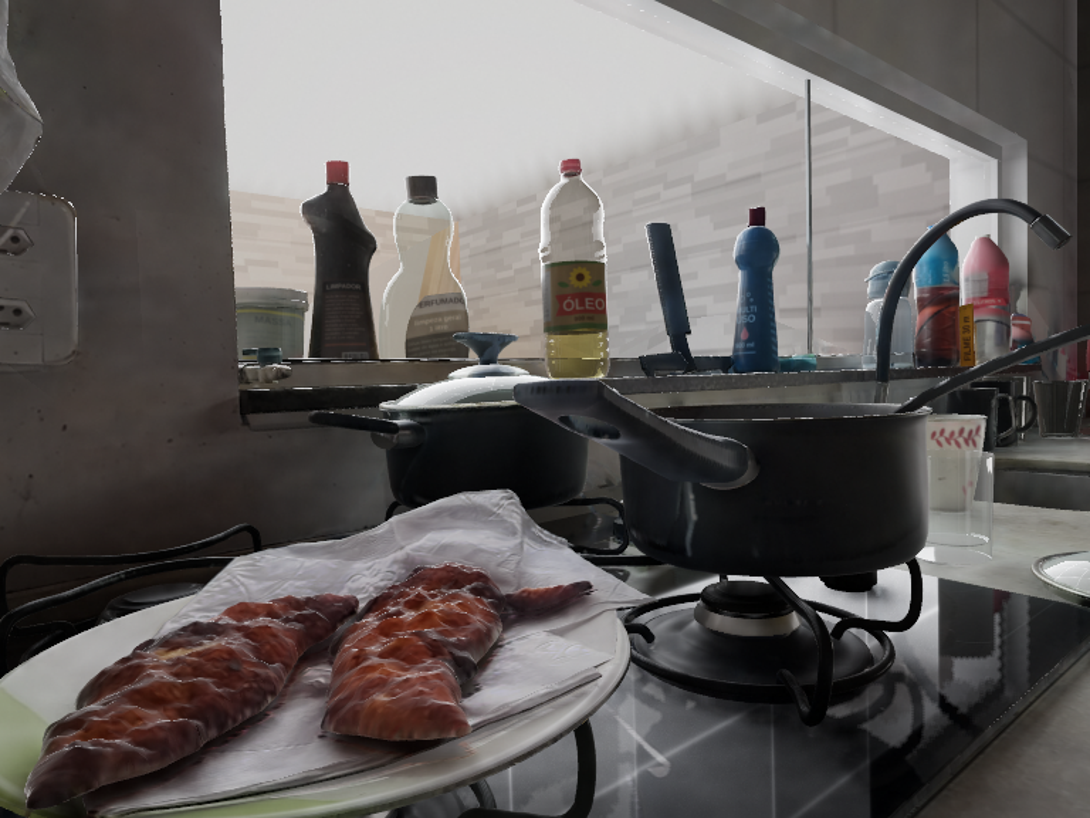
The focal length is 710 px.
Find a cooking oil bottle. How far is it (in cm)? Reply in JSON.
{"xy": [578, 328], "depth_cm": 81.3}
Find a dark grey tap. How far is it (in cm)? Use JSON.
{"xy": [1062, 235], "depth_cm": 86.3}
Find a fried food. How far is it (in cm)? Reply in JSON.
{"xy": [460, 621], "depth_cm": 22.7}
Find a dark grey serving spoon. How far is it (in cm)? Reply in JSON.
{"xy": [1077, 337], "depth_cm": 29.6}
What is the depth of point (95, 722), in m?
0.159
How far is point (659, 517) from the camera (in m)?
0.349
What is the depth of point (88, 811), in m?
0.138
